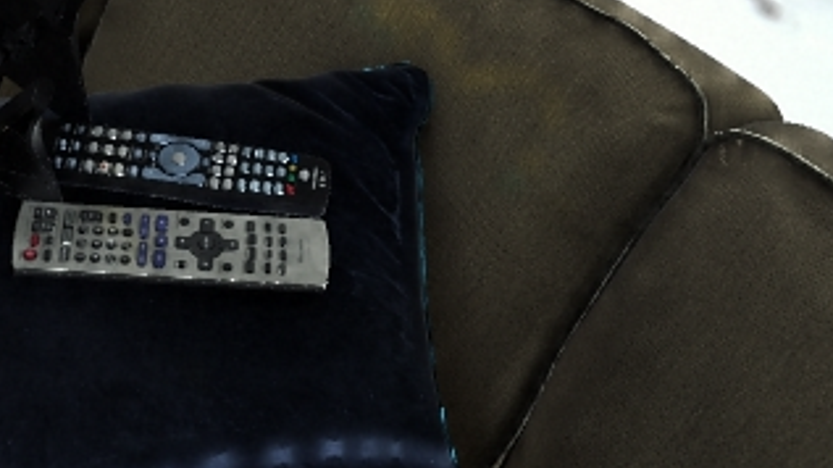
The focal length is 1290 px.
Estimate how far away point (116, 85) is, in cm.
118.7
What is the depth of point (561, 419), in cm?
89.5
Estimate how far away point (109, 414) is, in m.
0.730
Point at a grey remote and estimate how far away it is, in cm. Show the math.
Position in the image: (227, 245)
Endpoints: (13, 237), (327, 257)
Apparent size = sqrt((327 - 13)^2 + (257 - 237)^2) = 315 px
True size: about 19.1 cm
Depth = focal length * true size / apparent size = 1290 * 19.1 / 315 = 78.2 cm
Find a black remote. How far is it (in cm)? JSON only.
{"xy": [250, 190], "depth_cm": 82.1}
